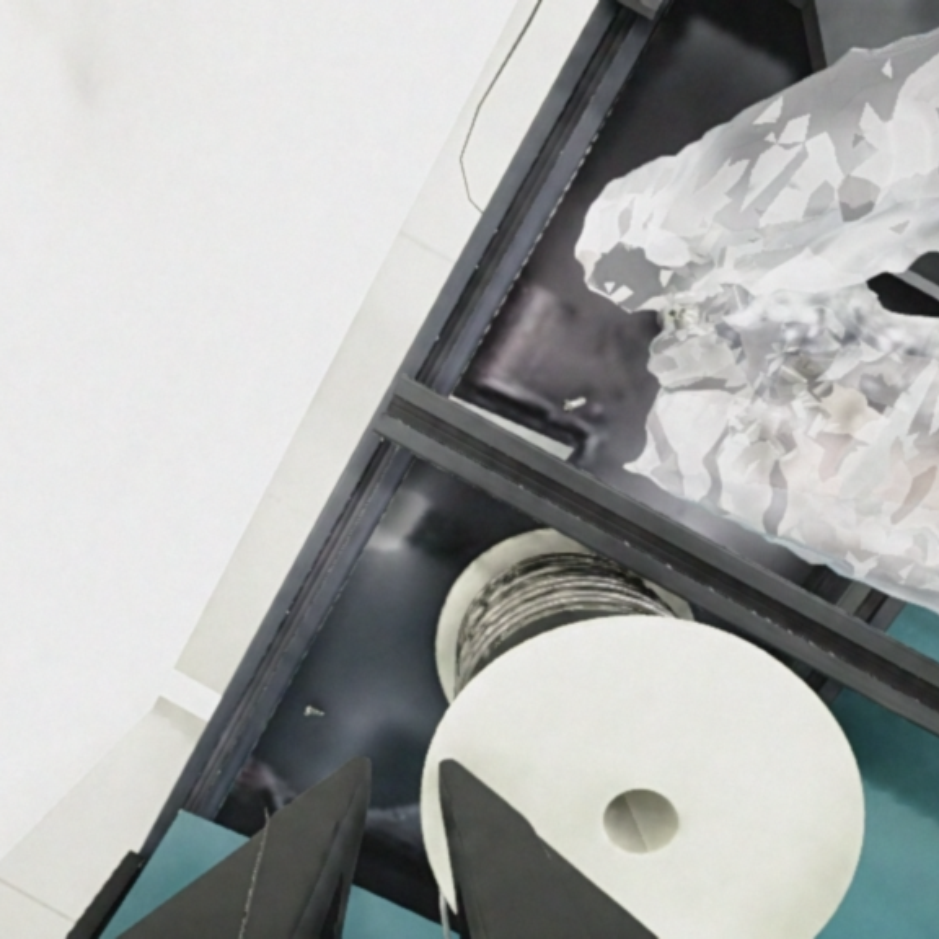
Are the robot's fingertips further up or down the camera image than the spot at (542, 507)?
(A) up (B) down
B
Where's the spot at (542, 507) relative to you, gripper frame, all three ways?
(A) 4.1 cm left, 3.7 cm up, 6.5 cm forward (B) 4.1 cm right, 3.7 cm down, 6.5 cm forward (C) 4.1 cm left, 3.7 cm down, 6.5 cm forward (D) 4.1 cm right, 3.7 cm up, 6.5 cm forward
D
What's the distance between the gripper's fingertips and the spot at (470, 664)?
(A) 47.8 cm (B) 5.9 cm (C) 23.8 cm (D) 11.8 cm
B
